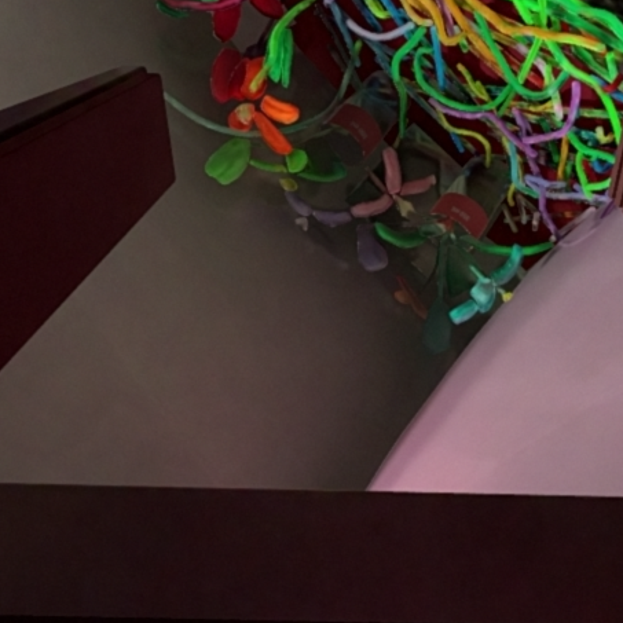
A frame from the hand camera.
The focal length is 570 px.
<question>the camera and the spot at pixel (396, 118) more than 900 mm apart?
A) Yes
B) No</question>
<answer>B</answer>
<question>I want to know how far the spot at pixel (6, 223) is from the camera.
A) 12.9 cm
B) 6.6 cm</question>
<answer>B</answer>
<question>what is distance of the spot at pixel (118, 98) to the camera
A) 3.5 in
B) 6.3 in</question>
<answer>A</answer>
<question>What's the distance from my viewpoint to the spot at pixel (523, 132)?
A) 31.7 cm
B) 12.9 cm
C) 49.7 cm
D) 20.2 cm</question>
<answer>C</answer>
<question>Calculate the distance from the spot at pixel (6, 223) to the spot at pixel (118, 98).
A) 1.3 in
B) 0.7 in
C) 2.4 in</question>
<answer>A</answer>
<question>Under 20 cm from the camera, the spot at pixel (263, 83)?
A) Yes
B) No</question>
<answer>B</answer>
